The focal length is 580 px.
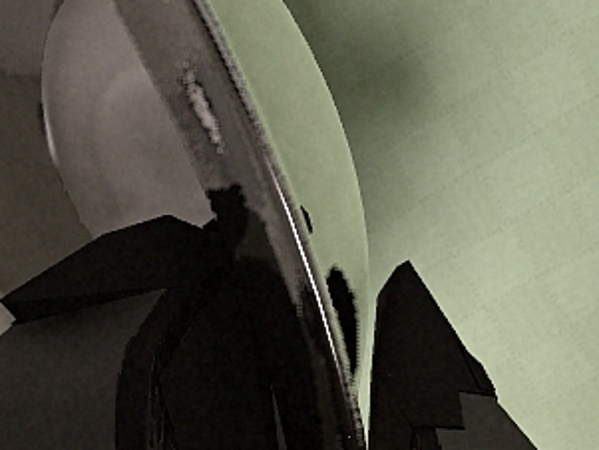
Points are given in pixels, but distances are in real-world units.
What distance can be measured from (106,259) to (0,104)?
0.154 meters

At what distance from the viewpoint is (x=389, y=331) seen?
3.10 inches

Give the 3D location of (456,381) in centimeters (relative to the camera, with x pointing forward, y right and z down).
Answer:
(7.1, 2.0, 1.9)

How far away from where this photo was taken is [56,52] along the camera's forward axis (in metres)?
0.175

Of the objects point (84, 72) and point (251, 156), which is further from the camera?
point (84, 72)

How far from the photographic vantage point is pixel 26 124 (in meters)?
0.189

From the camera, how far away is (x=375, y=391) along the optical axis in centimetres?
7.7

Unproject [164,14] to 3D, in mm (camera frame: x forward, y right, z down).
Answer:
(42, -9, -15)

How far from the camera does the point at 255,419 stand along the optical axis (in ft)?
0.247

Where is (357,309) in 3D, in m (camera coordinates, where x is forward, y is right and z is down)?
(0.086, 0.009, 0.012)

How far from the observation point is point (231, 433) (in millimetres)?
69

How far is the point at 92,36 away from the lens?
165 millimetres

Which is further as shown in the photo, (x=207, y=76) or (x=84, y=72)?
(x=84, y=72)

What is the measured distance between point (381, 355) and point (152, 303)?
0.109 feet

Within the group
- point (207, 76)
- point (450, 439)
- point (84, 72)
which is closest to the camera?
point (207, 76)

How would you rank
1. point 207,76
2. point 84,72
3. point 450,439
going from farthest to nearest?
point 84,72
point 450,439
point 207,76

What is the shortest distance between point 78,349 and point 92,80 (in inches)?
5.39

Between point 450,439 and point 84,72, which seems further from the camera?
point 84,72

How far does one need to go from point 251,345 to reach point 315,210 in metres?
0.018

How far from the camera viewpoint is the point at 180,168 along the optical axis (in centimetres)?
15.9

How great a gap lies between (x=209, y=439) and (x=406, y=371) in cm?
2.5

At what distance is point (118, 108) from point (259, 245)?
0.129 meters

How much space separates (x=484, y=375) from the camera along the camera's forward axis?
7.1 cm
